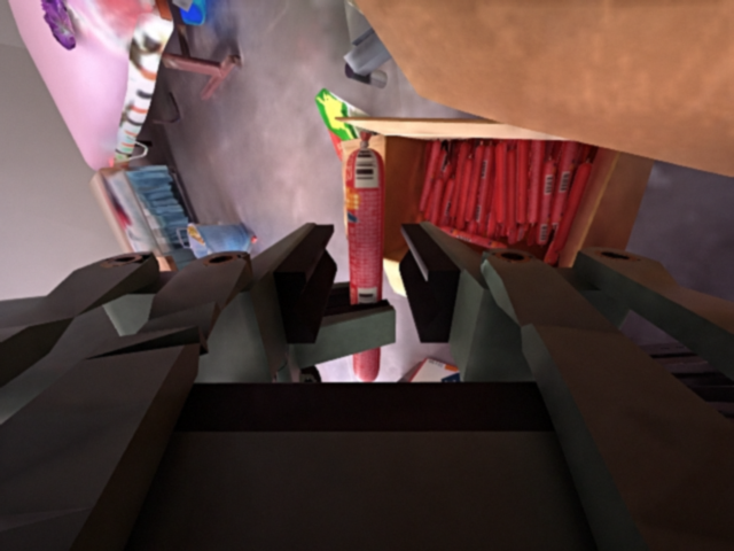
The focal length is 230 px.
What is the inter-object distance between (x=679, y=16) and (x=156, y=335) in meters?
0.13

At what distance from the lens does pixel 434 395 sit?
2.3cm

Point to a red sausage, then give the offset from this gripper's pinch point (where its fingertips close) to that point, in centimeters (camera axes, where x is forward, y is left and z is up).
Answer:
(357, 186), offset (-0.3, 0.4, 2.6)

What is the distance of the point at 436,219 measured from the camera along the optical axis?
1.670 ft

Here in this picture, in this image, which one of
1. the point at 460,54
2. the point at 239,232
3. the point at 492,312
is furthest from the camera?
the point at 239,232

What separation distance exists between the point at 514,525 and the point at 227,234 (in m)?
1.54

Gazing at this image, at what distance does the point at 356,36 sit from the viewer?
46.1 centimetres

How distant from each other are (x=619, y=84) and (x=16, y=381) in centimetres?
23.2

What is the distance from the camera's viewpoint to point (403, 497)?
1.6 cm

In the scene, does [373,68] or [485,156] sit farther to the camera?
[373,68]

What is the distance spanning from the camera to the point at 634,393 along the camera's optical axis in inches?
0.70

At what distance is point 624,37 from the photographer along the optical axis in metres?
0.07

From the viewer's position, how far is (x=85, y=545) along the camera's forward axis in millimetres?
12

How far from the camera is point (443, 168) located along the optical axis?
479 mm

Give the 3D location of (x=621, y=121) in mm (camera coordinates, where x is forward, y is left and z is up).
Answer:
(100, -110, 67)

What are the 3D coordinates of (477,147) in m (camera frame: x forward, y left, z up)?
(0.427, -0.203, 0.235)

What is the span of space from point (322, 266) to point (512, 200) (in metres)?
0.45
